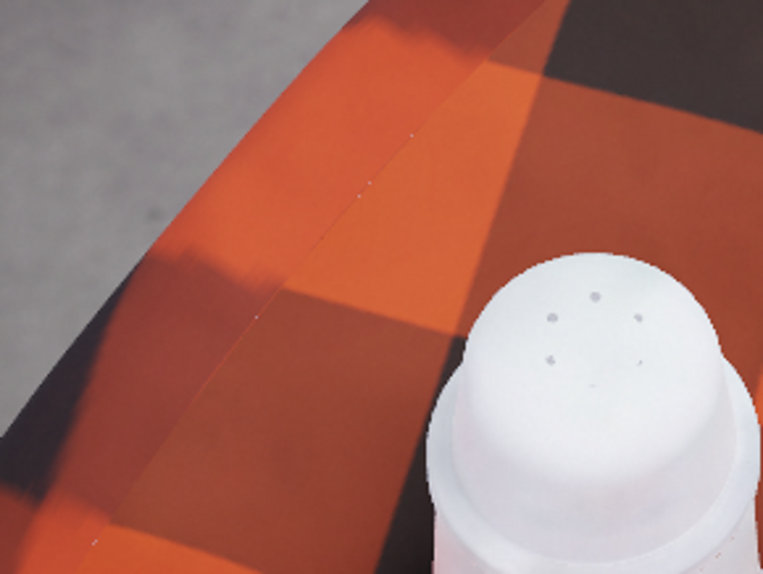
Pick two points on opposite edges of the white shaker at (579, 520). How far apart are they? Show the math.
Actual size ≈ 3.8 cm
Edges: (436, 520), (755, 520)
Size in pixels = 755 − 436 = 319 px
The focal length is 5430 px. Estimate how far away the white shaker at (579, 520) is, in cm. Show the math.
Distance = focal length × actual size / size in pixels = 5430 × 3.8 / 319 = 64.7 cm
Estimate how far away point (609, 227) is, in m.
0.701
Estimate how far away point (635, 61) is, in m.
0.713
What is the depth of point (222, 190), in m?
0.700
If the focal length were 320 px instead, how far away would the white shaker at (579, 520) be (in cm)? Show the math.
Distance = focal length × actual size / size in pixels = 320 × 3.8 / 319 = 3.8 cm
